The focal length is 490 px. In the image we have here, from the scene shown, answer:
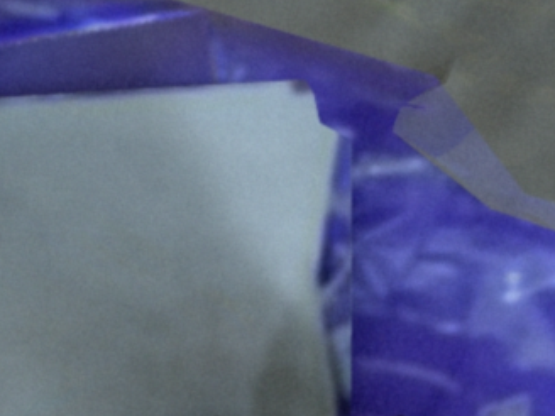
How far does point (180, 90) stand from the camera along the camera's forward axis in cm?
14.7

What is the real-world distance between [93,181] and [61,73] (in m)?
0.041

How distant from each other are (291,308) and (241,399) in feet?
0.092

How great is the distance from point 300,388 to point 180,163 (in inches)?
2.79

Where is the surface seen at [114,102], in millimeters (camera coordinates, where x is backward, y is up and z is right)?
(-148, 29, -46)

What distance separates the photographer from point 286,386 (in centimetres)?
12.8

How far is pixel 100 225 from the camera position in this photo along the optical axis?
142mm

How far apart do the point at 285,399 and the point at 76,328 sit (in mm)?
60

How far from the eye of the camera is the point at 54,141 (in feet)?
0.485

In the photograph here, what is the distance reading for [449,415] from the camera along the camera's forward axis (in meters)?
0.129

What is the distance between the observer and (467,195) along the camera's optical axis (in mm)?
138

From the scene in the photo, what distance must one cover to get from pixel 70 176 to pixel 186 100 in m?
0.039

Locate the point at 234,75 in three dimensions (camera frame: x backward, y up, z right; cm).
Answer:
(-14.9, 3.8, -1.2)

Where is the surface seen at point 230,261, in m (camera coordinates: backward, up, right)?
(-0.136, -0.015, -0.012)

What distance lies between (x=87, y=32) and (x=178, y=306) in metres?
0.092

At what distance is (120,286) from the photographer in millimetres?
138

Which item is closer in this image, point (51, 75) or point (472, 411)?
point (472, 411)

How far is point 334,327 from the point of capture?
0.130 m

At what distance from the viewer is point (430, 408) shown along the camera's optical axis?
0.131 m
